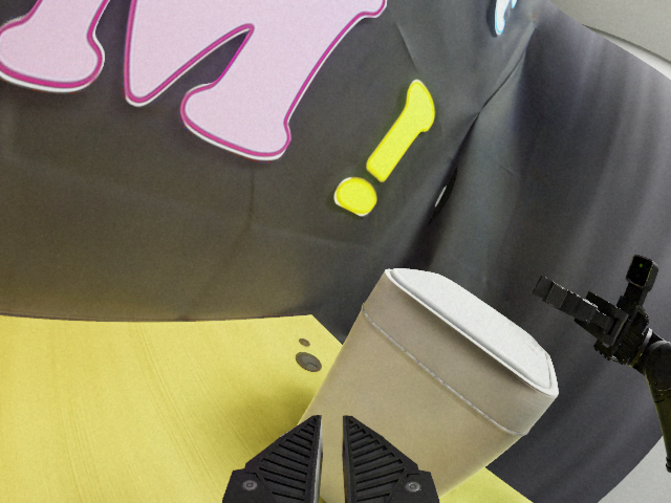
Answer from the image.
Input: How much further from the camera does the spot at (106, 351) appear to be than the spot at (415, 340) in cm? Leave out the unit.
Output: 8.4
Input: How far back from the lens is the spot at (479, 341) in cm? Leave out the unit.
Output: 20.5
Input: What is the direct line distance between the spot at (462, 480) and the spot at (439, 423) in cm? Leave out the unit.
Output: 7.7
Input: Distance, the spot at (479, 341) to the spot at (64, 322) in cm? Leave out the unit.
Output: 54.6
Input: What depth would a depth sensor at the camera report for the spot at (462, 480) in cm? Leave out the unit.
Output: 19.4
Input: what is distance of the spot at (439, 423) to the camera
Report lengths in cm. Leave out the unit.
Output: 20.7
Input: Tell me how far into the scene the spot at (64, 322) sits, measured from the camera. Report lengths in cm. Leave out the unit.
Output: 29.9
